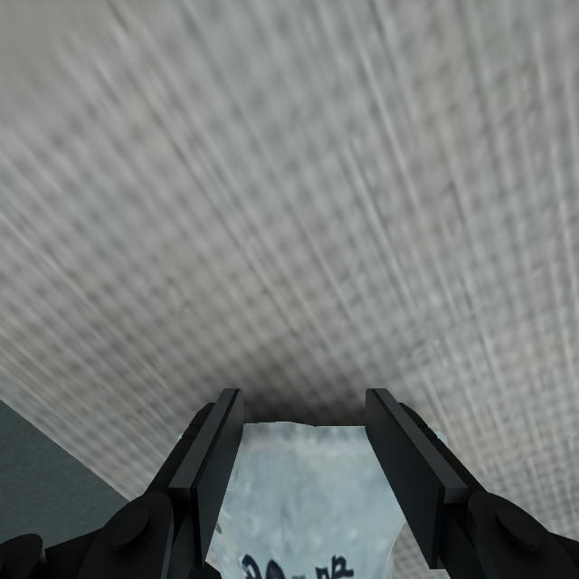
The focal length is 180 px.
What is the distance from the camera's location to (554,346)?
88mm

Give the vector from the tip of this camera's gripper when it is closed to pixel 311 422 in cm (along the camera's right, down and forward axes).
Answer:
(0.5, 1.9, 2.2)

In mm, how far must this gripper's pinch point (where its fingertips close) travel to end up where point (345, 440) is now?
23

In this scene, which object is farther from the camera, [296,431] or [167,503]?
[296,431]

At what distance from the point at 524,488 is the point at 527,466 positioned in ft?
0.065

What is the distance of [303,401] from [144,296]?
3.48 inches

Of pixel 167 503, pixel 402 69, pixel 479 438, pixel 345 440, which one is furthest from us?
pixel 479 438

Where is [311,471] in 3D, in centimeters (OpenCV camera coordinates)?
(0.9, 7.8, 7.9)

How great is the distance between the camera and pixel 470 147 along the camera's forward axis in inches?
2.58

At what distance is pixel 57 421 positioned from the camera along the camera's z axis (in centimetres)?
9.4

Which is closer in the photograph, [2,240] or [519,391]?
[2,240]

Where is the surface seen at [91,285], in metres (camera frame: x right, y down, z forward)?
(-0.081, -0.002, 0.076)

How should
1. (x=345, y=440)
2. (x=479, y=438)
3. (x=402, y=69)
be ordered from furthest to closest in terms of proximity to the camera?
(x=479, y=438)
(x=345, y=440)
(x=402, y=69)

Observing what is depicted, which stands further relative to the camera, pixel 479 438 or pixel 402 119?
pixel 479 438

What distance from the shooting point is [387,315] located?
8.2cm

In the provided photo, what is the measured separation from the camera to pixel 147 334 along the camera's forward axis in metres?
0.082

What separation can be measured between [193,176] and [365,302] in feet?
0.272

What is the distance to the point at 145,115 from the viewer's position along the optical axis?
6.1 cm

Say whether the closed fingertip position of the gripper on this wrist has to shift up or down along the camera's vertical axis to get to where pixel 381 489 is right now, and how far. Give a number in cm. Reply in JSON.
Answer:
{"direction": "down", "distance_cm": 3.6}

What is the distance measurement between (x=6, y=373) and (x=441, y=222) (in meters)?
0.203

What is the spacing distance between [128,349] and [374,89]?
140 millimetres

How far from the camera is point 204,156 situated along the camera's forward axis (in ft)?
0.212

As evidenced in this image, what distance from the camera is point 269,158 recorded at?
0.065m

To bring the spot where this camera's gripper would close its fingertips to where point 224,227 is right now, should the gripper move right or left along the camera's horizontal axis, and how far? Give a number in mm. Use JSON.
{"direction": "left", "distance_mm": 31}

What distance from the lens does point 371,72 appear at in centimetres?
6.0

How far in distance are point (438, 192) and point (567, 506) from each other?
0.737ft

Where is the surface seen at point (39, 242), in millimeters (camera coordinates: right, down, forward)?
(-96, -18, 71)
